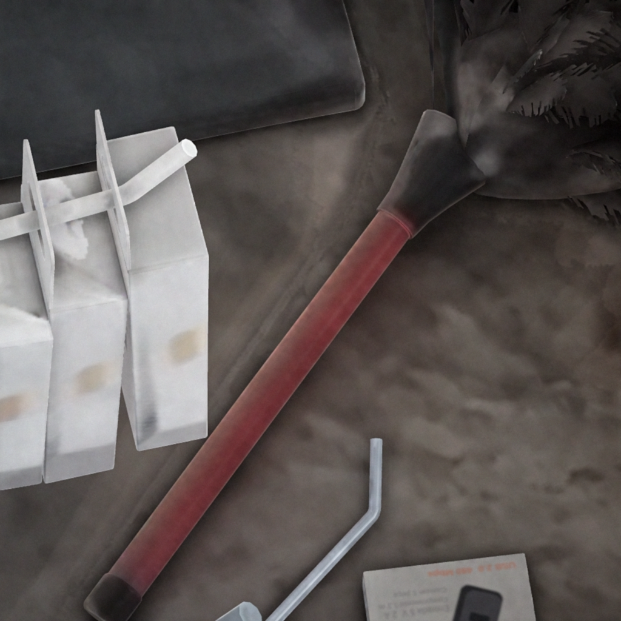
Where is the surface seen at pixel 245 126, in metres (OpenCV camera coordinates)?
(-0.026, -0.073, 0.967)

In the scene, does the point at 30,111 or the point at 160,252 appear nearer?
the point at 160,252

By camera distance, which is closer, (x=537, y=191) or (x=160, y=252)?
(x=160, y=252)

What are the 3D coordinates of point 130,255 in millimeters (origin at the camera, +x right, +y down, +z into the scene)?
(-40, -12, 540)

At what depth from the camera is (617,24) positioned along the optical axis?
89.2 centimetres

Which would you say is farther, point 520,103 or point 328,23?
point 328,23

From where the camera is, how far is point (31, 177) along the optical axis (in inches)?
21.11

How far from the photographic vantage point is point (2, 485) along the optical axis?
0.621 metres

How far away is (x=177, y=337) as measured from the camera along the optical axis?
1.872 ft

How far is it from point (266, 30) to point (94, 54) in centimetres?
6.9

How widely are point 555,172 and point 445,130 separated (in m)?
0.045

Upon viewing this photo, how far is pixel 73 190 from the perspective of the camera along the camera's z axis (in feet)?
1.840

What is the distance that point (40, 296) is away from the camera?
0.552 m

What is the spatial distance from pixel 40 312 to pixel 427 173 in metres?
0.389

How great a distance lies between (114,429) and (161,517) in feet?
0.908

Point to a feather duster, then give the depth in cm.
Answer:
(514, 130), 90.2 cm

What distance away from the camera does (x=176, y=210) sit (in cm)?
54.6

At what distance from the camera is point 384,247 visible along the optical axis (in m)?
0.919
